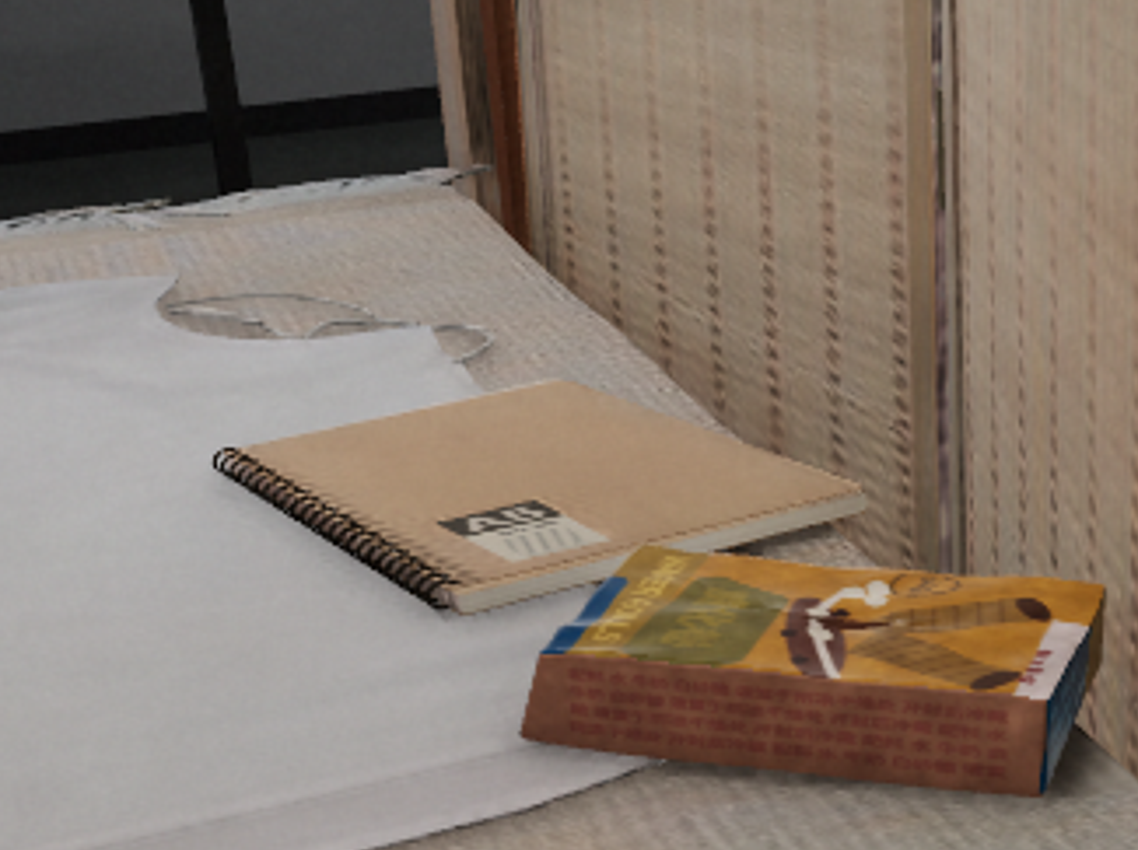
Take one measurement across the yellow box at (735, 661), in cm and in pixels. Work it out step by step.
Real size ≈ 14.7 cm
Edges: (546, 646), (1088, 691)
Size in pixels = √((1088 − 546)² + (691 − 646)²) = 544 px
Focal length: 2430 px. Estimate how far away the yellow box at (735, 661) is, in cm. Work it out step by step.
Depth = focal length × real size ÷ size in pixels = 2430 × 14.7 ÷ 544 = 65.7 cm
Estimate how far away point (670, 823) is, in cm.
62.5
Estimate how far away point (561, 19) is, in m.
1.362
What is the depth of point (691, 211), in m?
1.260
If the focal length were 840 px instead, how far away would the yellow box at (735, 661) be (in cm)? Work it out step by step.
Depth = focal length × real size ÷ size in pixels = 840 × 14.7 ÷ 544 = 22.7 cm
